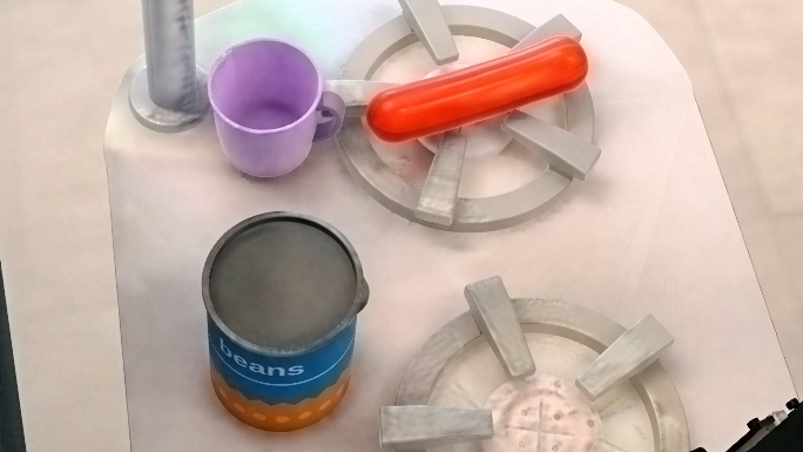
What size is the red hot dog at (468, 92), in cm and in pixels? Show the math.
Actual span ≈ 11.1 cm
Opposite edges: (367, 125), (586, 56)
Span in the image = sqrt((586 - 367)^2 + (125 - 56)^2) = 230 px
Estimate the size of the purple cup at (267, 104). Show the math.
Actual span ≈ 6.4 cm
Opposite edges: (228, 49), (306, 158)
Span in the image = sqrt((306 - 228)^2 + (158 - 49)^2) = 134 px
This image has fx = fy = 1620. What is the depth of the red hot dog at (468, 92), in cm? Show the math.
Distance = focal length * actual span / span in the image = 1620 * 11.1 / 230 = 78.2 cm
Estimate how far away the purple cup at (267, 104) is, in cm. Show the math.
Distance = focal length * actual span / span in the image = 1620 * 6.4 / 134 = 77.4 cm
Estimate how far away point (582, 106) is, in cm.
80.2
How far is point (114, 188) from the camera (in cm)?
76.1
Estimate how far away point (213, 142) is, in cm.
78.1
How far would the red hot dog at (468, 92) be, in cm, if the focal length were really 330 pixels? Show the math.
Distance = focal length * actual span / span in the image = 330 * 11.1 / 230 = 15.9 cm
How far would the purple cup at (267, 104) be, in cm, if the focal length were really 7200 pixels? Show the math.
Distance = focal length * actual span / span in the image = 7200 * 6.4 / 134 = 343.9 cm
